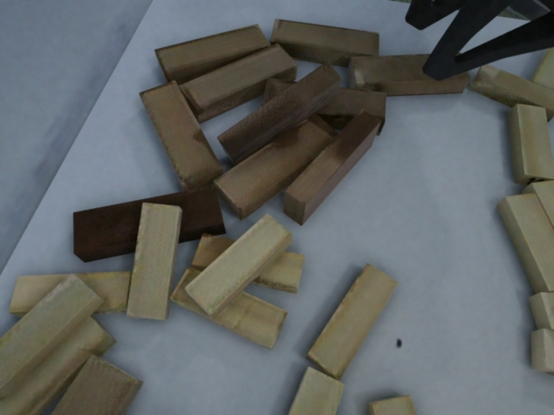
Depth comparison between the spot at column 516, row 350 and the spot at column 326, row 115: which is farther? -> The spot at column 326, row 115.
Depth comparison between the spot at column 550, row 69 and the light block at pixel column 253, row 318: which is farther? -> The spot at column 550, row 69.
Depth comparison between the spot at column 335, row 106 and the spot at column 507, row 0: which is farther? -> The spot at column 335, row 106.
How far is the spot at column 151, row 115 from me, looking through this camera, in cm? -> ~22 centimetres.
Along the viewing direction, how far away is the spot at column 411, row 169, in cm? -> ~22 centimetres.
From the light block at pixel column 253, row 318, how far is the spot at column 507, row 0, in cm? -> ~17 centimetres.
